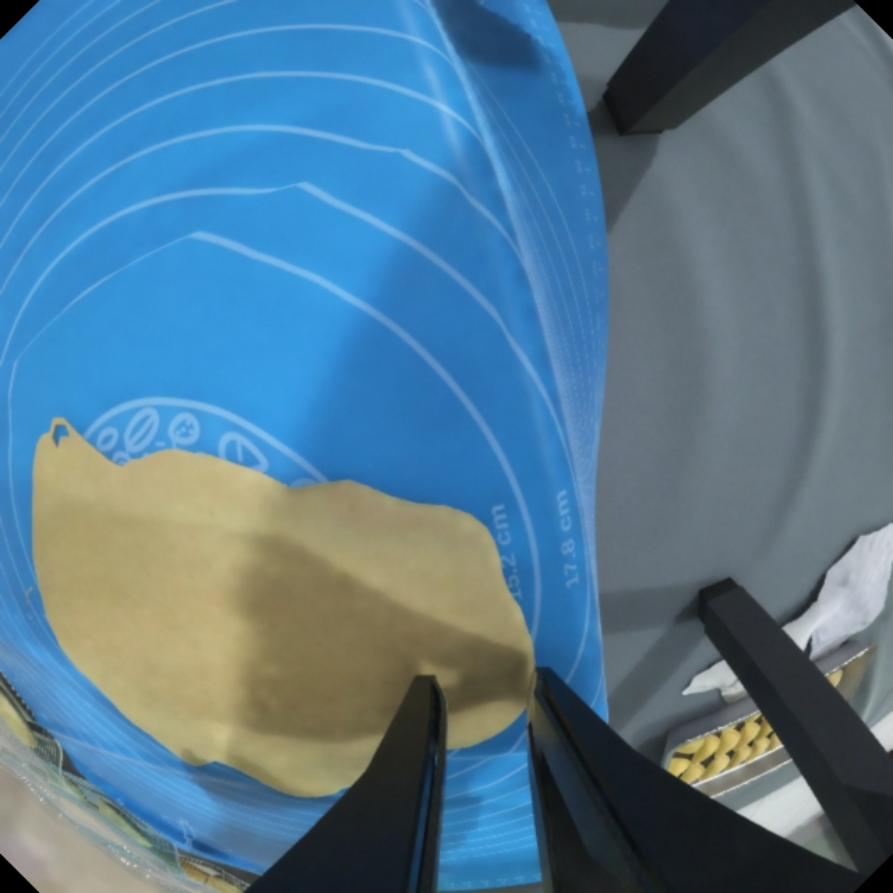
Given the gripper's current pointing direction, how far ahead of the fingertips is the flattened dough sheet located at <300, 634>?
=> Around 6 mm
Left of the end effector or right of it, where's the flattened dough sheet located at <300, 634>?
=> Left
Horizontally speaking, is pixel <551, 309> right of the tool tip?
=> Yes
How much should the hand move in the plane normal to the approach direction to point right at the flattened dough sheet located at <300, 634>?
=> 40 mm left; 13 mm up
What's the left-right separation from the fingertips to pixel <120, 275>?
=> 74 mm left
